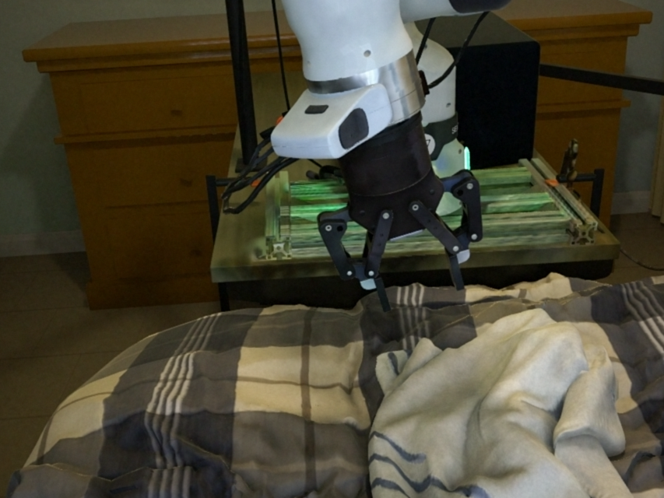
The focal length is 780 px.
is the point at <382, 205> behind the point at <499, 171> depth-wise
Reply YES or NO. NO
is the point at <580, 29> behind the point at <456, 53> depth-wise
Reply YES or NO. YES
is the point at <243, 152> behind the point at <433, 96> depth-wise
Reply YES or NO. YES
I need the actual distance from the point at <499, 171> to the point at <243, 152>, not the on-screen one. 0.48 metres
Give the 3D distance separating the point at <433, 96> and the point at <382, 205>. 0.48 metres
Estimate how far from the lens the point at <152, 489> is. 0.74 metres
